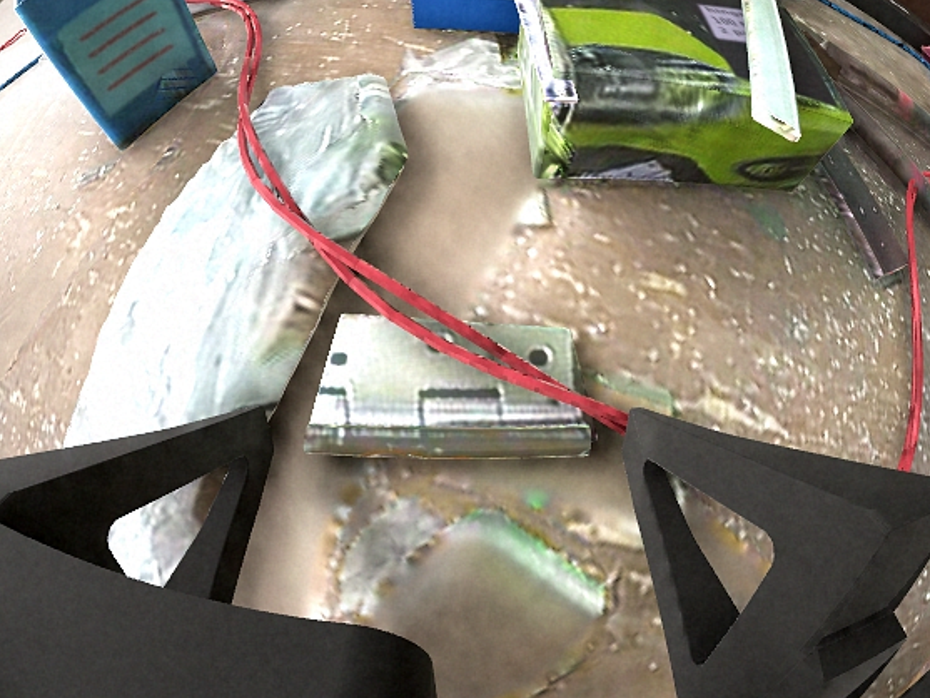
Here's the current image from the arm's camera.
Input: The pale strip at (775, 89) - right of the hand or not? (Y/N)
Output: Y
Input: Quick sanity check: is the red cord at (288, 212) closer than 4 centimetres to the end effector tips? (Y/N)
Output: N
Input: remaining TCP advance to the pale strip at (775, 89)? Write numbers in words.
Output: three centimetres
